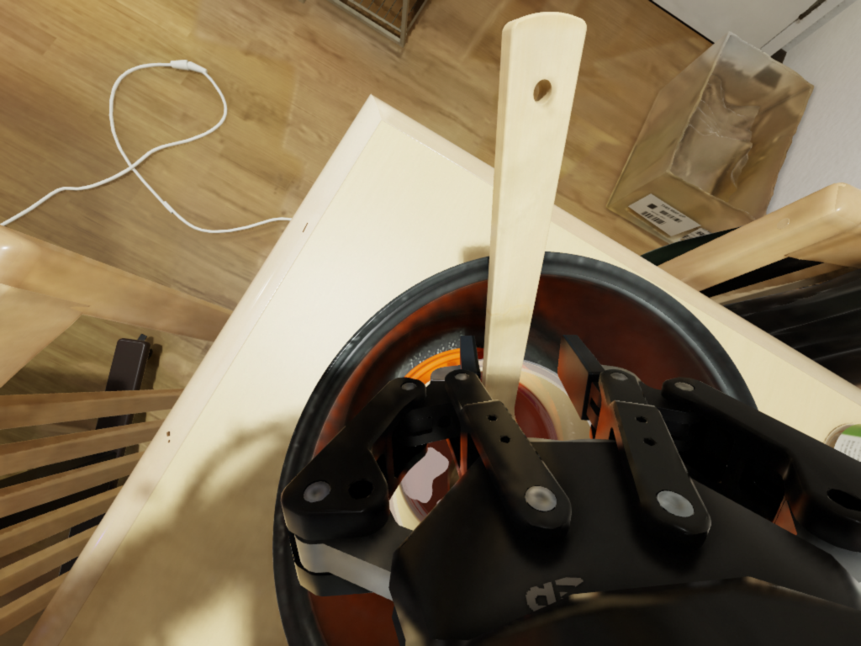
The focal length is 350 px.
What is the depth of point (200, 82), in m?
1.059
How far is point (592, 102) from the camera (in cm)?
126.4
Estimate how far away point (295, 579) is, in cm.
14.0
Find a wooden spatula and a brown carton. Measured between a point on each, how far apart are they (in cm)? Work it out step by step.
Wooden spatula: pixel (515, 274), depth ≈ 15.9 cm
Brown carton: pixel (681, 150), depth ≈ 107.2 cm
Gap in the image plane ≈ 88.0 cm
Depth gap = 107.2 - 15.9 = 91.3 cm
Straight-line distance = sqrt(gap in the image plane^2 + depth gap^2) = sqrt(88.0^2 + 91.3^2) = 126.8 cm
